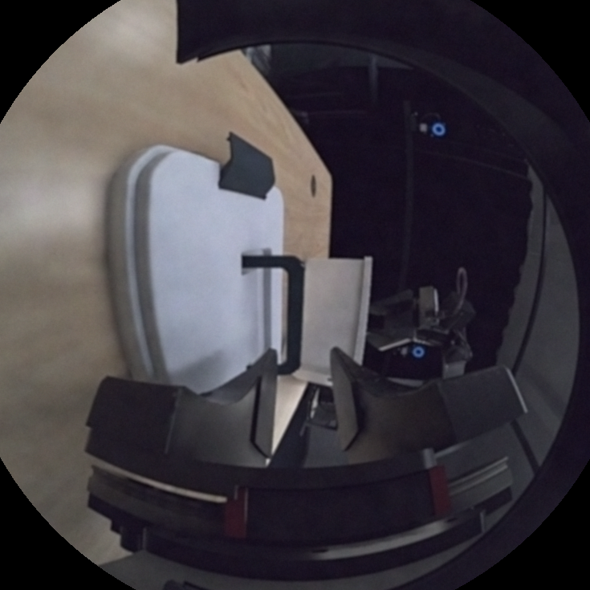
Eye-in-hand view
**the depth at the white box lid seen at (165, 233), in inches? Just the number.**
3.7

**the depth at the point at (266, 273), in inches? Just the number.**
8.8

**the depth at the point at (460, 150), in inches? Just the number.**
46.2

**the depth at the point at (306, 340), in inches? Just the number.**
14.4

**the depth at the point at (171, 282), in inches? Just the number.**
4.0

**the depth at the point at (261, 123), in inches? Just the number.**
8.2

